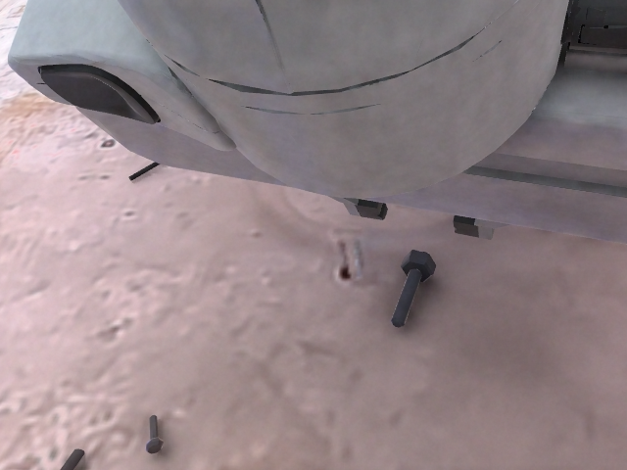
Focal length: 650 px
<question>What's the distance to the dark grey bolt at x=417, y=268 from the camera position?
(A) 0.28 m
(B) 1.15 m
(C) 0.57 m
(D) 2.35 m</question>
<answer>A</answer>
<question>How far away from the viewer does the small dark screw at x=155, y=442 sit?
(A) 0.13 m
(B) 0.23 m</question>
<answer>B</answer>
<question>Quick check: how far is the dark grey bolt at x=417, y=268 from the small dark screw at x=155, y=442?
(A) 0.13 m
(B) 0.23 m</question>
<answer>A</answer>
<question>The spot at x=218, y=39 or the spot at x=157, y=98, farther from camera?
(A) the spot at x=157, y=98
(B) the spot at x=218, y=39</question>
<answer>A</answer>
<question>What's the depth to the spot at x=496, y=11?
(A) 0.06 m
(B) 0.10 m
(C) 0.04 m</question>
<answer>B</answer>
